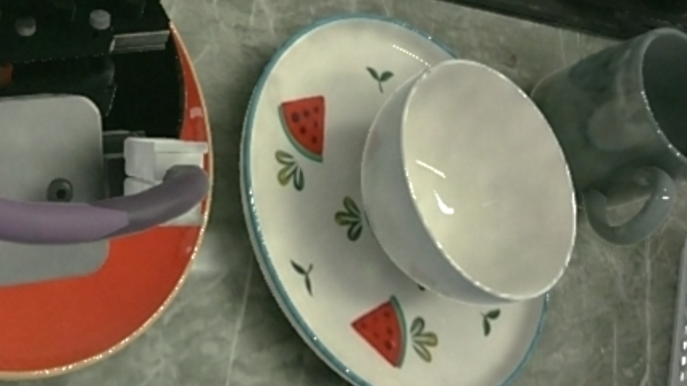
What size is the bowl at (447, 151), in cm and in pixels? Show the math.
Physical span ≈ 12.1 cm
Edge pixels: (468, 60), (468, 303)
Span in the image = 303 - 60 = 243 px
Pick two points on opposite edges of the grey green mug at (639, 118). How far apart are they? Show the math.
Physical span ≈ 9.5 cm
Edge pixels: (609, 46), (675, 201)
Span in the image = sqrt((675 - 609)^2 + (201 - 46)^2) = 168 px
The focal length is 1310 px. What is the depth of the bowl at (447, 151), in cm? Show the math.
Depth = focal length * physical span / span in the image = 1310 * 12.1 / 243 = 65.2 cm
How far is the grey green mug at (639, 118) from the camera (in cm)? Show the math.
Depth = focal length * physical span / span in the image = 1310 * 9.5 / 168 = 74.1 cm
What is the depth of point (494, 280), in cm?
65.0
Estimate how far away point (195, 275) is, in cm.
60.0
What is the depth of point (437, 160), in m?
0.681
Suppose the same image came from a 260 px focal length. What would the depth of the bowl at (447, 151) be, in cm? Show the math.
Depth = focal length * physical span / span in the image = 260 * 12.1 / 243 = 12.9 cm
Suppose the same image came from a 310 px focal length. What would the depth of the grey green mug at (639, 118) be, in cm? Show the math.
Depth = focal length * physical span / span in the image = 310 * 9.5 / 168 = 17.5 cm
